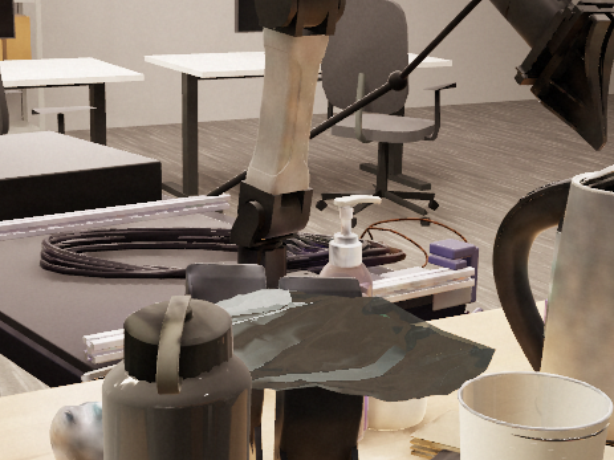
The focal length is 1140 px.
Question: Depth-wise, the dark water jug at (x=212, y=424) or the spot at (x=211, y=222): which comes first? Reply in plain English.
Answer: the dark water jug at (x=212, y=424)

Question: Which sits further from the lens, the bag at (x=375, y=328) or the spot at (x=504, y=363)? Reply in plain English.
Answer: The spot at (x=504, y=363), by depth.

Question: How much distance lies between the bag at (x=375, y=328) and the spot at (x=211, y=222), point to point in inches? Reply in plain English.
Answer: 48.7 in or so.

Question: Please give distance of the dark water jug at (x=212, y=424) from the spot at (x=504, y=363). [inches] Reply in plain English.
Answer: Close to 24.1 in.

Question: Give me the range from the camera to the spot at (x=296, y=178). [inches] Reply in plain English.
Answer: Its depth is about 54.7 in.

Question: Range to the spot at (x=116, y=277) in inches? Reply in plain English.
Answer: The camera is 60.6 in from the spot at (x=116, y=277).

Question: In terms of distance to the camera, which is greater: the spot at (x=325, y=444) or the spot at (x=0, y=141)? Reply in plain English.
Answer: The spot at (x=0, y=141), by depth.

